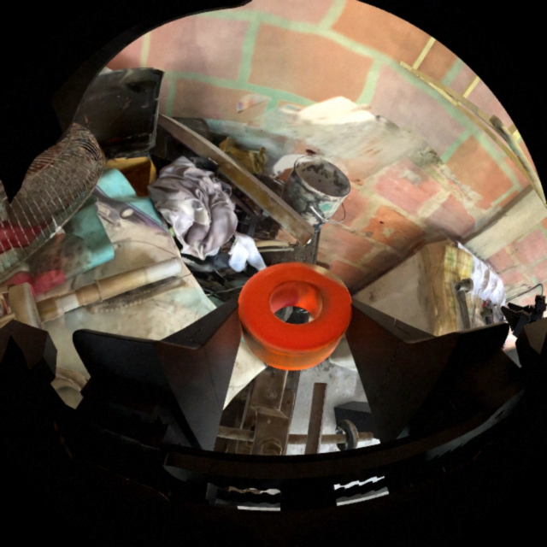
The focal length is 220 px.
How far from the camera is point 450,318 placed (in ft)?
1.848

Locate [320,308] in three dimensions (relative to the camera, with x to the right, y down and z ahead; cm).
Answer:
(2.2, 1.7, 10.4)

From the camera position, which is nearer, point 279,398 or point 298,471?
point 298,471

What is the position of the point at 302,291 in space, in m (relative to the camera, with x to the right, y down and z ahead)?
(0.015, 0.009, 0.111)

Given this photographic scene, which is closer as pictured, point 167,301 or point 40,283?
point 40,283

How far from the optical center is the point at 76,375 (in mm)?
129

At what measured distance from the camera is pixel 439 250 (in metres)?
0.659

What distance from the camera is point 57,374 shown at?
11.5 cm

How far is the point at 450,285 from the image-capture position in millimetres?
617

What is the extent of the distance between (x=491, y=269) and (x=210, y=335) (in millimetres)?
1237

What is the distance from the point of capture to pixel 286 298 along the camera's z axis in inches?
4.59

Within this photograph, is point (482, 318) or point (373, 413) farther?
point (482, 318)

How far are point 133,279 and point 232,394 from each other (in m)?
0.196

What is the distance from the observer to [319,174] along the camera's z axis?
1.972 feet

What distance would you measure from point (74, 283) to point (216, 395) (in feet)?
0.822

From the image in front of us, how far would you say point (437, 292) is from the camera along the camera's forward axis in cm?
61.1

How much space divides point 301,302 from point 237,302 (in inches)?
1.42
